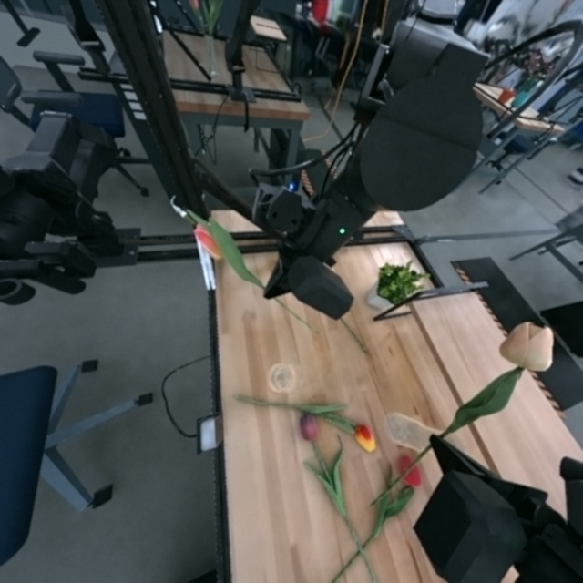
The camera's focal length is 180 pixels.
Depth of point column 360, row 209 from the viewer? roughly 17.0 centimetres
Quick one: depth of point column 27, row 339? roughly 100.2 centimetres
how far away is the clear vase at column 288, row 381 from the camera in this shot roughly 40.2 centimetres
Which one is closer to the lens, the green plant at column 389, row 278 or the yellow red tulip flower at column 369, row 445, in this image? the yellow red tulip flower
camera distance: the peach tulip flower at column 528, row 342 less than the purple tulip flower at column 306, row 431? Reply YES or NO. YES
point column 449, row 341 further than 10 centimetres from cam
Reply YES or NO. YES
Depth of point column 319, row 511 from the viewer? roughly 32.5 centimetres
